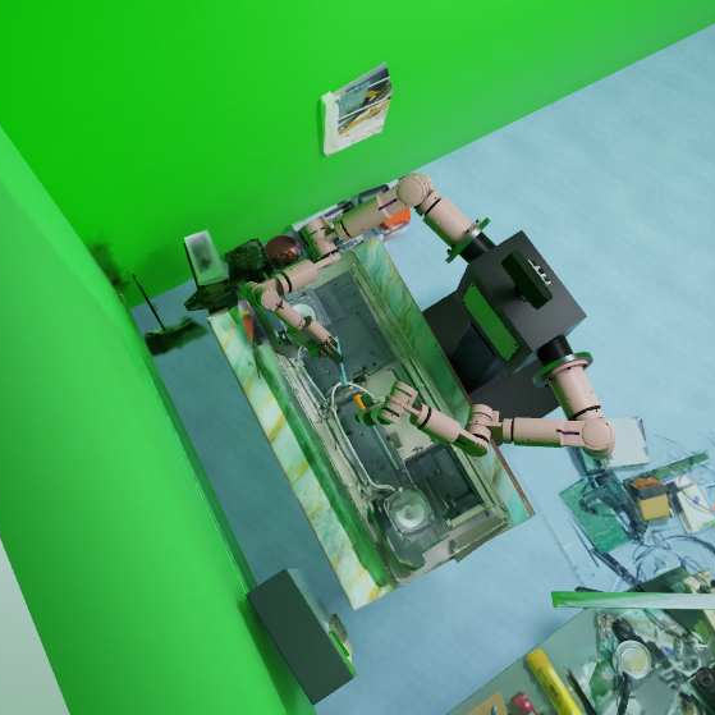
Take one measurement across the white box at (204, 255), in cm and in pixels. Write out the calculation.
True span ≈ 18.5 cm
Edges: (197, 232), (213, 282)
Apparent span = sqrt((213 - 197)^2 + (282 - 232)^2) = 52 px
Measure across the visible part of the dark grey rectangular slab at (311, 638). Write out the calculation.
True span ≈ 32.1 cm
Edges: (273, 575), (340, 686)
Apparent span = sqrt((340 - 273)^2 + (686 - 575)^2) = 130 px
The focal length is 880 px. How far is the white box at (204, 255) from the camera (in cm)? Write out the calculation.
Distance = focal length * true span / apparent span = 880 * 18.5 / 52 = 313.1 cm
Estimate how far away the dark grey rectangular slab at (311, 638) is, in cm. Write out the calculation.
Distance = focal length * true span / apparent span = 880 * 32.1 / 130 = 217.3 cm
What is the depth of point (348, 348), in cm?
269.6
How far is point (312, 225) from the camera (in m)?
2.487
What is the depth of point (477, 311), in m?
2.477
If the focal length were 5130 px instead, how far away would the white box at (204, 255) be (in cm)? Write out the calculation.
Distance = focal length * true span / apparent span = 5130 * 18.5 / 52 = 1825.1 cm
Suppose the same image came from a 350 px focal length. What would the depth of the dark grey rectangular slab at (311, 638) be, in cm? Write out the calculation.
Distance = focal length * true span / apparent span = 350 * 32.1 / 130 = 86.4 cm
